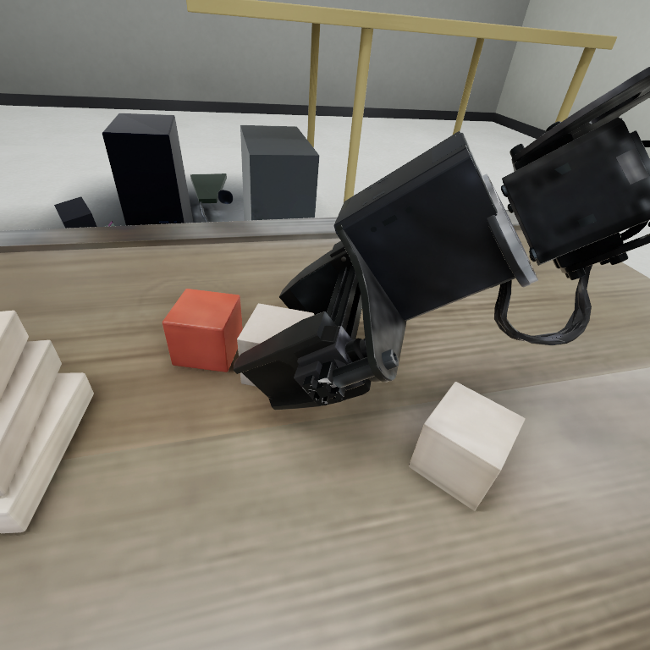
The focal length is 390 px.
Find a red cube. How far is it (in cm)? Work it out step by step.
Position in the image: (193, 339)
Opposite edges: (197, 368), (206, 291)
Size in pixels = sqrt((206 - 197)**2 + (368 - 291)**2) = 78 px
Real size ~ 3.9 cm
Depth = focal length * real size / size in pixels = 390 * 3.9 / 78 = 19.5 cm
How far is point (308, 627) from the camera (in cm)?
11.4
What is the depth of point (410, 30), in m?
1.080
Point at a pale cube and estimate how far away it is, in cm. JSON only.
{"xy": [461, 450], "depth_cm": 13.5}
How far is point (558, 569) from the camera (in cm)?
13.2
